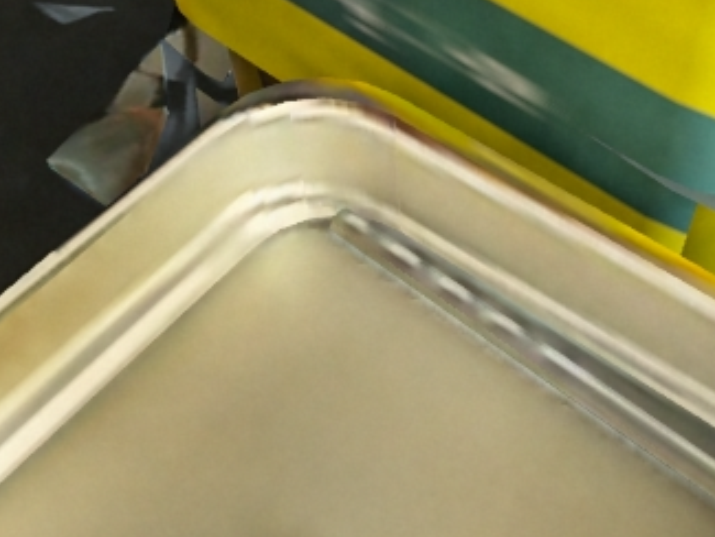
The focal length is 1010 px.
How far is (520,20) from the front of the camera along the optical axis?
12.4cm

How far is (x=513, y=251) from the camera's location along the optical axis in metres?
0.143

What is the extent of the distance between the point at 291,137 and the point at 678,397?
0.066 m

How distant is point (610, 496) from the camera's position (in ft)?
0.433

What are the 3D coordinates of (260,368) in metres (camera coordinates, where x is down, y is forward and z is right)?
(0.015, 0.148, -0.014)

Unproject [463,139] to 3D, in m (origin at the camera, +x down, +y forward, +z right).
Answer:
(-0.017, 0.137, 0.014)

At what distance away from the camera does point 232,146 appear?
0.472ft

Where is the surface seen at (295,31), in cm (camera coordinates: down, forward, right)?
(-3.6, 16.3, -0.9)

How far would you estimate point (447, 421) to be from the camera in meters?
0.140

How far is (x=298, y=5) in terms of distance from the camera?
0.158 metres

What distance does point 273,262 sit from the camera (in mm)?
159

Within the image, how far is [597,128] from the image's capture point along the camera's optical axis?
0.126 m

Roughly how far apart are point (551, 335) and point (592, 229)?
0.025m

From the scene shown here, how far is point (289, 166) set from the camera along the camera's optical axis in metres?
0.153
